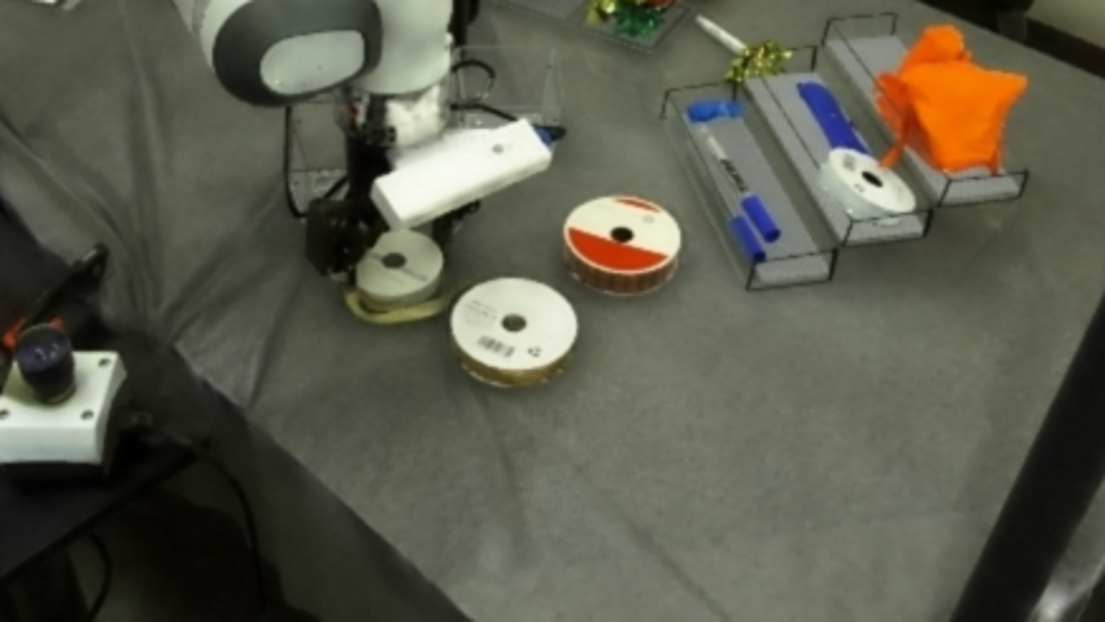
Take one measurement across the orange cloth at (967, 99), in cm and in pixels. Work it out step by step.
Physical size ≈ 10.9 cm
Opposite edges: (888, 93), (1013, 103)
Size in the image = √((1013 − 888)² + (103 − 93)²) = 125 px
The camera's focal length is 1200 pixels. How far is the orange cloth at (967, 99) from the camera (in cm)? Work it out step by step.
Depth = focal length × physical size / size in the image = 1200 × 10.9 / 125 = 104.6 cm
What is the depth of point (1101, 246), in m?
1.071
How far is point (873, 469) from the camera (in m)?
0.878
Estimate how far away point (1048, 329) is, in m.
0.990
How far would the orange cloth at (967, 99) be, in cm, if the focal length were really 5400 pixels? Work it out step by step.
Depth = focal length × physical size / size in the image = 5400 × 10.9 / 125 = 470.9 cm
